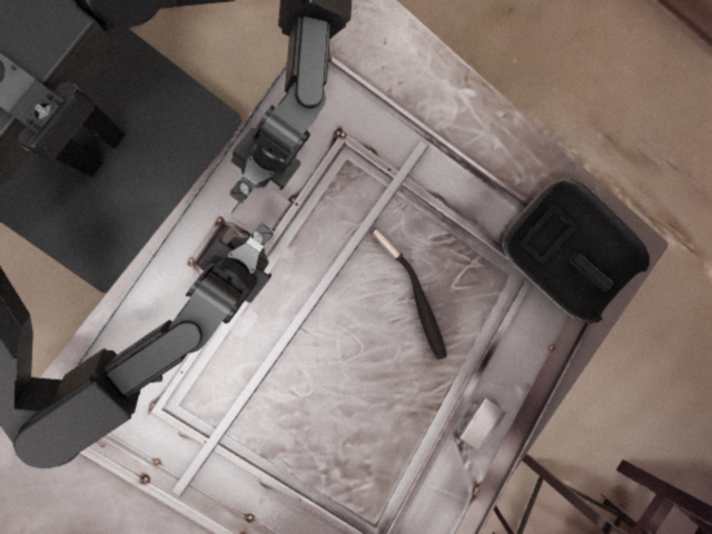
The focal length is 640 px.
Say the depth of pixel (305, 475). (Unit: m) 1.30 m
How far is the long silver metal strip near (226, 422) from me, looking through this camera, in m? 1.25 m
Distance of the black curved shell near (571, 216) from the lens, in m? 1.35 m
